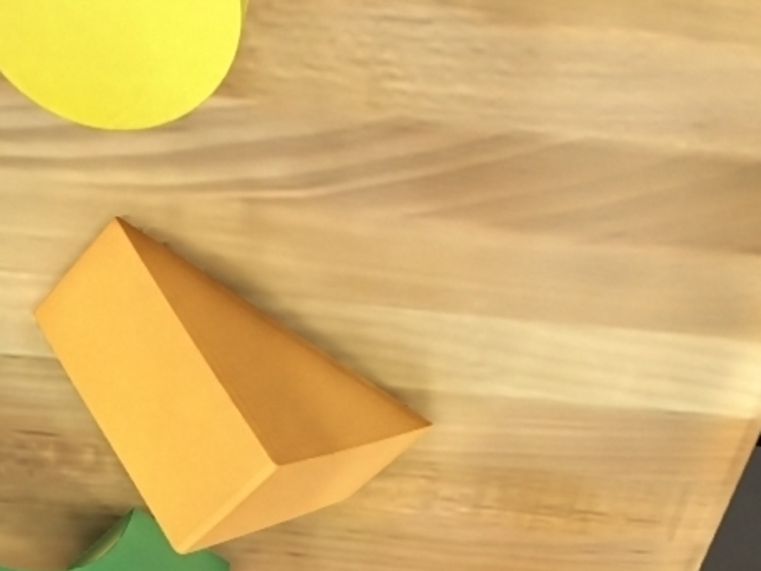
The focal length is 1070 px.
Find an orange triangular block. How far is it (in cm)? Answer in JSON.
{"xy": [212, 371], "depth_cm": 24.2}
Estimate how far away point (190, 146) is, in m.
0.245
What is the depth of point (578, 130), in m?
0.247
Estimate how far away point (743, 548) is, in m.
1.809
